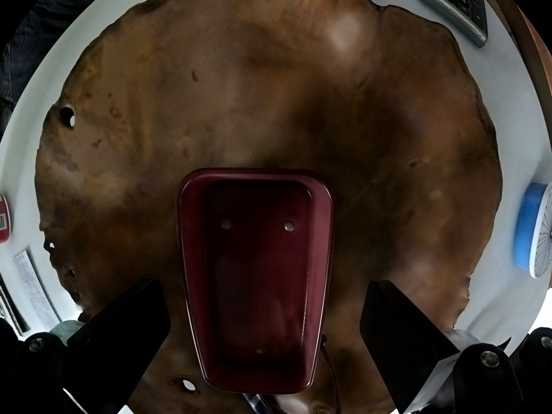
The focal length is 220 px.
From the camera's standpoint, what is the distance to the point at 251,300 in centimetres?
8.5

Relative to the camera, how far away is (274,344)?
89mm

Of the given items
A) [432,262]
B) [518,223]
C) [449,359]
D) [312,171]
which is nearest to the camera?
[449,359]

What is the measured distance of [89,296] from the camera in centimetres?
7.5

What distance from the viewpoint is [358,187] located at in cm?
10.1

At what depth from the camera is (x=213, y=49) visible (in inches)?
2.58

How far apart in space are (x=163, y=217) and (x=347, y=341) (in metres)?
0.127

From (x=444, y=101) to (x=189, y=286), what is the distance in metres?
0.130

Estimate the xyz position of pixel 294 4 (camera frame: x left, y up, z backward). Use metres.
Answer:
(-0.007, 0.076, -0.056)

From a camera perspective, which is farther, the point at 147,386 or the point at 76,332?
the point at 147,386

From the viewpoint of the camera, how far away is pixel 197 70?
7.0cm

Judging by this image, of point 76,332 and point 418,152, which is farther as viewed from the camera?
point 418,152

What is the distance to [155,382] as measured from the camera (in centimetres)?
10.0

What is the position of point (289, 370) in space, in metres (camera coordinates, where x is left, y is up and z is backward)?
(-0.007, -0.082, -0.087)

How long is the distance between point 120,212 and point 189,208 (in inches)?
1.99

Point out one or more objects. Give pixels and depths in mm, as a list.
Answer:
- red toy wagon [231,294]: 84 mm
- flat whitish strip [58,321]: 132 mm

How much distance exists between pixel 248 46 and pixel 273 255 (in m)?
0.081

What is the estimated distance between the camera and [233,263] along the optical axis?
0.082 meters
